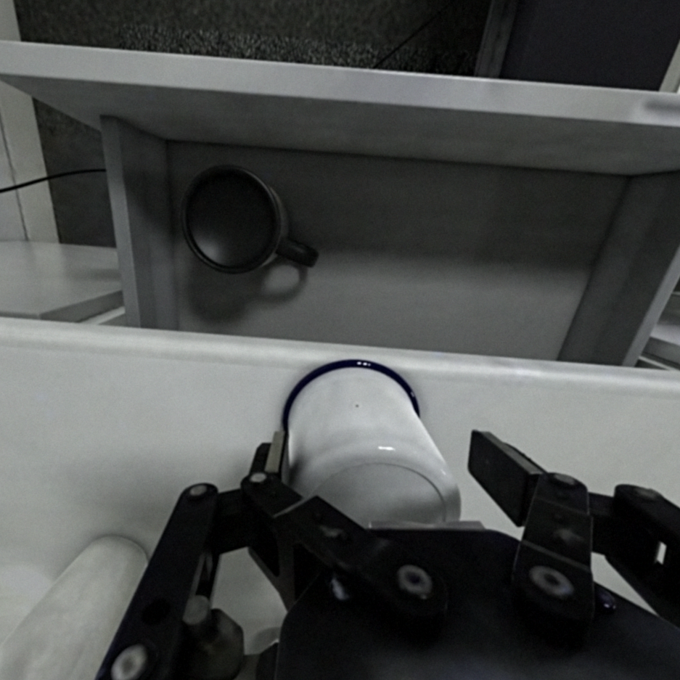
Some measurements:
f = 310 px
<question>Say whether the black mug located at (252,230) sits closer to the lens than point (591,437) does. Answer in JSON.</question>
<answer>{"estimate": false}</answer>
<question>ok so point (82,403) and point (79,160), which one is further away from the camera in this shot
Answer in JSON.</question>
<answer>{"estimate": "point (79,160)"}</answer>
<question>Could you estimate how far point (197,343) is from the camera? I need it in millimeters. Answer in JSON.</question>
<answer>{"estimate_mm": 191}</answer>
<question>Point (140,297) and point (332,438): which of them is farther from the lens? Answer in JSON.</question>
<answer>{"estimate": "point (140,297)"}</answer>
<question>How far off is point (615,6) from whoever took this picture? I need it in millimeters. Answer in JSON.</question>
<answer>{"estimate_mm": 767}</answer>
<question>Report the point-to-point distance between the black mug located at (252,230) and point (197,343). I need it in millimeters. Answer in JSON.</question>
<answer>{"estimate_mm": 131}</answer>
